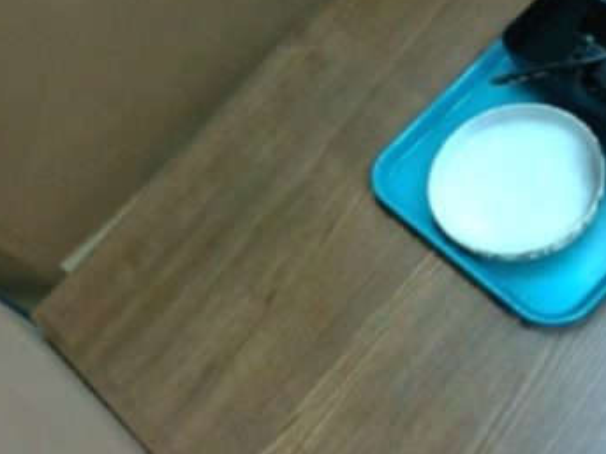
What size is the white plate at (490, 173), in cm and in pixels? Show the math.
Real span: about 18.2 cm
Edge pixels: (430, 179), (603, 179)
Apparent span = 603 - 430 = 173 px
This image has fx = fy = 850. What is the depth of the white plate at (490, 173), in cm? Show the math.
Distance = focal length * real span / apparent span = 850 * 18.2 / 173 = 89.4 cm
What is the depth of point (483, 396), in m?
0.844
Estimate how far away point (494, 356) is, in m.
0.860
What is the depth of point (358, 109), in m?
1.075
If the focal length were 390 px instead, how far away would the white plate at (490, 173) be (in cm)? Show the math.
Distance = focal length * real span / apparent span = 390 * 18.2 / 173 = 41.0 cm
